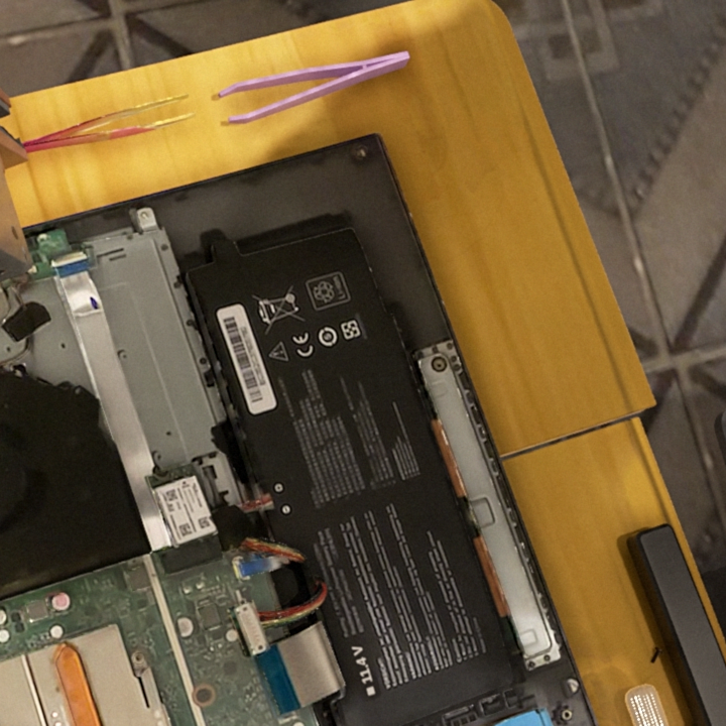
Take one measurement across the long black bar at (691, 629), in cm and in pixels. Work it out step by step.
Physical size: about 1.9 cm
Edges: (663, 640), (710, 622)
Size in the image = sqrt((710 - 663)^2 + (640 - 622)^2) = 50 px
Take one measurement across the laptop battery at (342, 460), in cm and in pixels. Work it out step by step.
Physical size: about 17.7 cm
Edges: (270, 248), (429, 714)
Size in the image = sqrt((429 - 270)^2 + (714 - 248)^2) = 492 px
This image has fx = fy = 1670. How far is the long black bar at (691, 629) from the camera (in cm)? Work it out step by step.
Depth = focal length * physical size / size in the image = 1670 * 1.9 / 50 = 63.5 cm
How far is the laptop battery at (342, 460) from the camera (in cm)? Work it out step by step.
Depth = focal length * physical size / size in the image = 1670 * 17.7 / 492 = 60.1 cm
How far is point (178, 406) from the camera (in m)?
0.595
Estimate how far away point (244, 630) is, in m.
0.575
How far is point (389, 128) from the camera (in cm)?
65.4
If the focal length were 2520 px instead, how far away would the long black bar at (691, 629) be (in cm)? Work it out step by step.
Depth = focal length * physical size / size in the image = 2520 * 1.9 / 50 = 95.8 cm
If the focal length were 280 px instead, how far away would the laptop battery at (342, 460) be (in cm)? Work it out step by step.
Depth = focal length * physical size / size in the image = 280 * 17.7 / 492 = 10.1 cm
